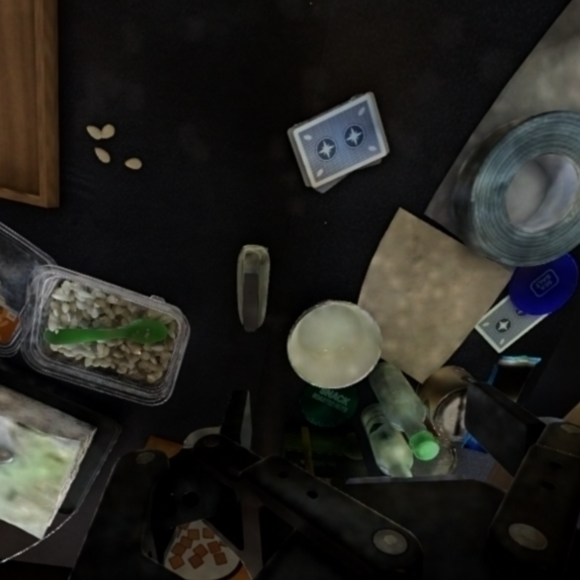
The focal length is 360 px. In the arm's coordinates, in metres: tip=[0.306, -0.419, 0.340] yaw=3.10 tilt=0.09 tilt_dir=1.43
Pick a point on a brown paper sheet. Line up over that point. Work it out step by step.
Brown paper sheet: at (405, 289)
Spot straight below the gripper: (304, 262)
Gap right in the image ≈ 0.132 m
Gap up in the image ≈ -0.039 m
Image right, in the arm's axes = (cos(yaw), sin(yaw)) = (cos(3.10), sin(3.10)) = (-0.999, 0.042)
Image up, in the arm's axes = (-sin(yaw), cos(yaw)) = (-0.042, -0.999)
Move = gap right × image right + gap up × image up = 0.132 × (-0.999, 0.042) + (-0.039) × (-0.042, -0.999) = (-0.130, 0.045) m
New position = tip + move = (0.306, -0.419) + (-0.130, 0.045) = (0.176, -0.374) m
Length of the move = √((-0.130)² + 0.045²) = 0.138 m
Lined up before the move (within 0.02 m)? 0.138 ≥ 0.02, so no
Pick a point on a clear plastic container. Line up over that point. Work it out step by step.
Clear plastic container: at (79, 374)
Spot straight below the gripper: (304, 262)
Gap right in the image ≈ -0.292 m
Gap up in the image ≈ -0.121 m
Image right, in the arm's axes = (cos(yaw), sin(yaw)) = (cos(3.10), sin(3.10)) = (-0.999, 0.042)
Image up, in the arm's axes = (-sin(yaw), cos(yaw)) = (-0.042, -0.999)
Move = gap right × image right + gap up × image up = -0.292 × (-0.999, 0.042) + (-0.121) × (-0.042, -0.999) = (0.297, 0.109) m
New position = tip + move = (0.306, -0.419) + (0.297, 0.109) = (0.603, -0.310) m
Length of the move = √(0.297² + 0.109²) = 0.316 m
Lined up before the move (within 0.02 m)? 0.316 ≥ 0.02, so no
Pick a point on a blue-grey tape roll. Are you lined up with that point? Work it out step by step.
Blue-grey tape roll: at (577, 139)
Spot straight below the gripper: (304, 262)
Gap right in the image ≈ 0.278 m
Gap up in the image ≈ 0.124 m
Image right, in the arm's axes = (cos(yaw), sin(yaw)) = (cos(3.10), sin(3.10)) = (-0.999, 0.042)
Image up, in the arm's axes = (-sin(yaw), cos(yaw)) = (-0.042, -0.999)
Move = gap right × image right + gap up × image up = 0.278 × (-0.999, 0.042) + 0.124 × (-0.042, -0.999) = (-0.283, -0.112) m
New position = tip + move = (0.306, -0.419) + (-0.283, -0.112) = (0.023, -0.531) m
Length of the move = √((-0.283)² + (-0.112)²) = 0.304 m
Lined up (within 0.02 m)? 0.304 ≥ 0.02, so no
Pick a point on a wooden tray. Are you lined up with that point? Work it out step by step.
Wooden tray: at (46, 81)
Spot straight below the gripper: (304, 262)
Gap right in the image ≈ -0.264 m
Gap up in the image ≈ 0.198 m
Image right, in the arm's axes = (cos(yaw), sin(yaw)) = (cos(3.10), sin(3.10)) = (-0.999, 0.042)
Image up, in the arm's axes = (-sin(yaw), cos(yaw)) = (-0.042, -0.999)
Move = gap right × image right + gap up × image up = -0.264 × (-0.999, 0.042) + 0.198 × (-0.042, -0.999) = (0.255, -0.209) m
New position = tip + move = (0.306, -0.419) + (0.255, -0.209) = (0.561, -0.628) m
Length of the move = √(0.255² + (-0.209)²) = 0.330 m
Lined up (within 0.02 m)? 0.330 ≥ 0.02, so no
